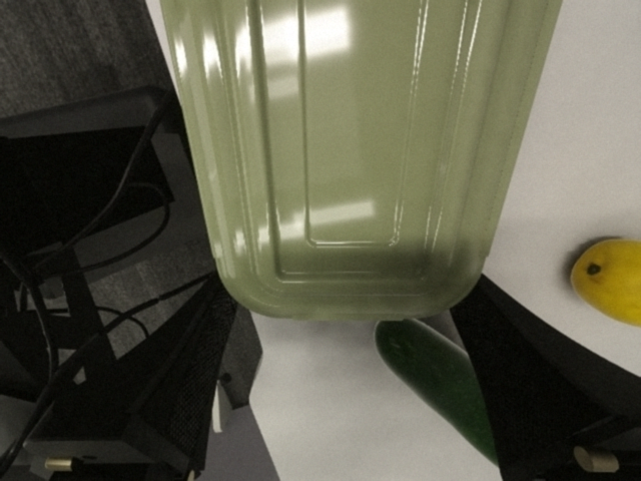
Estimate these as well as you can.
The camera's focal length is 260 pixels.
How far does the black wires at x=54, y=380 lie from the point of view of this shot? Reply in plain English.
The scene depth at the black wires at x=54, y=380 is 170 mm.
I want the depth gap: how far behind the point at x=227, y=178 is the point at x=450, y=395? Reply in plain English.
The point at x=450, y=395 is farther from the camera than the point at x=227, y=178 by 63 mm.
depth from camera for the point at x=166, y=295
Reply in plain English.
The distance from the camera to the point at x=166, y=295 is 210 mm.
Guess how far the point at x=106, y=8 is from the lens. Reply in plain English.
The distance between the camera and the point at x=106, y=8 comes out to 663 mm.
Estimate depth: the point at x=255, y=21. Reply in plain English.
The estimated depth of the point at x=255, y=21 from the camera is 62 mm.
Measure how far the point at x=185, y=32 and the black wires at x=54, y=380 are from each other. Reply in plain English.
The vector from the point at x=185, y=32 to the black wires at x=54, y=380 has a length of 230 mm.
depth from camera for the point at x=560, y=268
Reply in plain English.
The scene depth at the point at x=560, y=268 is 158 mm.
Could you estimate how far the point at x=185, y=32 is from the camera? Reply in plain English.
Looking through the camera, the point at x=185, y=32 is about 67 mm away.
